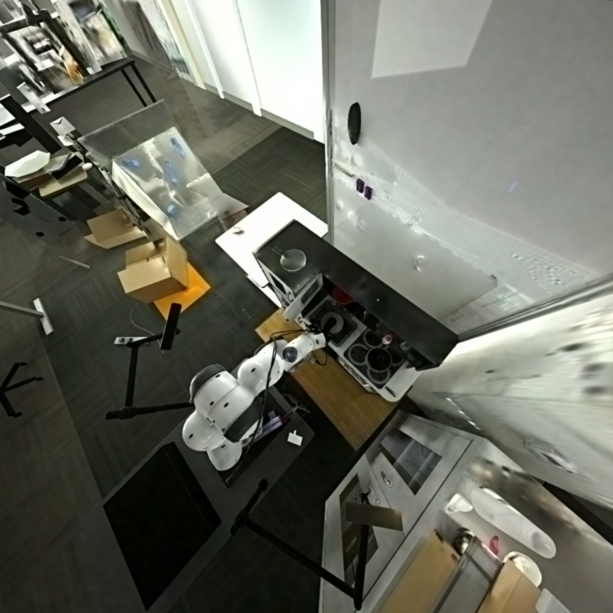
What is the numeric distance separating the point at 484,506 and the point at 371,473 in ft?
2.577

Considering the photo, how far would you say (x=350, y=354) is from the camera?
1099 mm

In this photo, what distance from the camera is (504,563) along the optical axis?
1.520 ft

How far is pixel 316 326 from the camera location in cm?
107.3

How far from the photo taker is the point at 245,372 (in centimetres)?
56.5

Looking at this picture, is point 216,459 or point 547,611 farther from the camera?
point 216,459

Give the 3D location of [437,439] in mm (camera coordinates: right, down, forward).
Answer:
(638, 647, 969)

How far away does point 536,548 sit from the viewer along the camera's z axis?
1.592 feet

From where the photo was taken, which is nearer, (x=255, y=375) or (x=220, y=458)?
(x=255, y=375)

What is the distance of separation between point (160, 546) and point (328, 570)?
779 mm

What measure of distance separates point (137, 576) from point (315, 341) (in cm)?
130.5

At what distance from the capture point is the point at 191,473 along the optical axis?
106.5 cm

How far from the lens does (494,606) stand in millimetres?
424

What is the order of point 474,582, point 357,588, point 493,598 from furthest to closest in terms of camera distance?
1. point 357,588
2. point 474,582
3. point 493,598

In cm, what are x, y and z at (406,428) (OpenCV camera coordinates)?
(66.4, 81.1, 131.6)

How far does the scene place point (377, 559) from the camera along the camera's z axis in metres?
0.734

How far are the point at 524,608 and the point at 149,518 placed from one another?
1378mm
